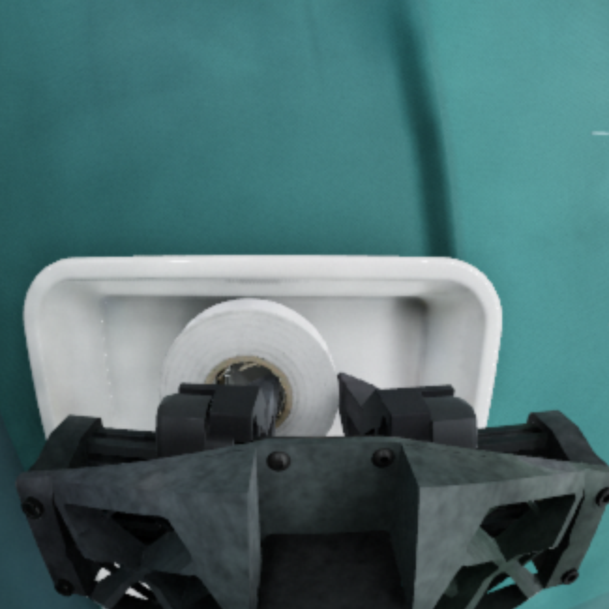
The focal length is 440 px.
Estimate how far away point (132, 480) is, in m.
0.080
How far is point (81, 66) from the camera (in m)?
0.201
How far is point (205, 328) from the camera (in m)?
0.173
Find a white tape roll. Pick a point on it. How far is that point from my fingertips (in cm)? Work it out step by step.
Where the fingertips would meet: pixel (307, 386), depth ≈ 19.5 cm
White tape roll: pixel (253, 332), depth ≈ 17.4 cm
Forward = object depth - fingertip depth = 17.4 - 19.5 = -2.1 cm
Right of the fingertips ≈ -2.2 cm
Down from the fingertips ≈ -2.6 cm
Total distance = √(forward² + right² + down²) = √((-2.1)² + (-2.2)² + (-2.6)²) = 4.0 cm
